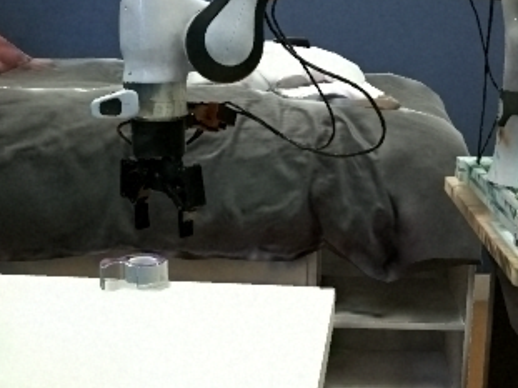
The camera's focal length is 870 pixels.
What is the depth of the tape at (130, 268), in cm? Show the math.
Actual size ≈ 7.2 cm
Edges: (100, 271), (167, 271)
Apparent size = 167 - 100 = 67 px
Depth = focal length · actual size / apparent size = 870 · 7.2 / 67 = 93.5 cm
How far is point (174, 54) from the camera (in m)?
1.171
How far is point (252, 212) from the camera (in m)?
2.122
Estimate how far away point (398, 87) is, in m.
2.888
